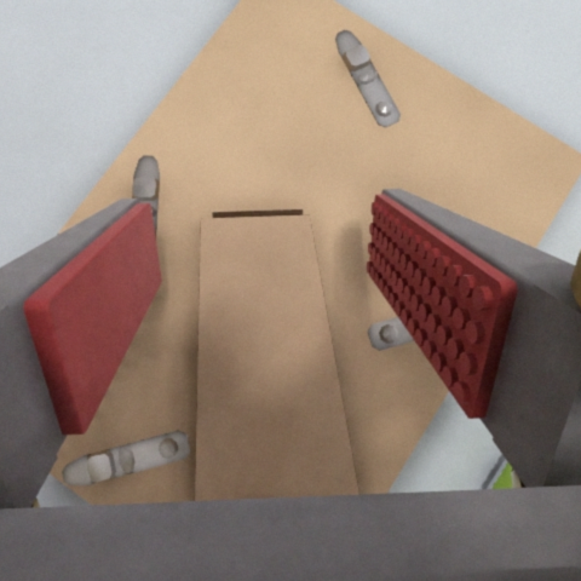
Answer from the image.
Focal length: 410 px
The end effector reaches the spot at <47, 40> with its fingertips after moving 2.9 in left, 2.0 in up and 2.5 in forward.
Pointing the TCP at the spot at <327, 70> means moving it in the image up.
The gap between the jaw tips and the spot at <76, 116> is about 3.3 in.
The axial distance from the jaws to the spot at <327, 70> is 2.1 in.
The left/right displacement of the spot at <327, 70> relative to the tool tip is 0.9 in right.
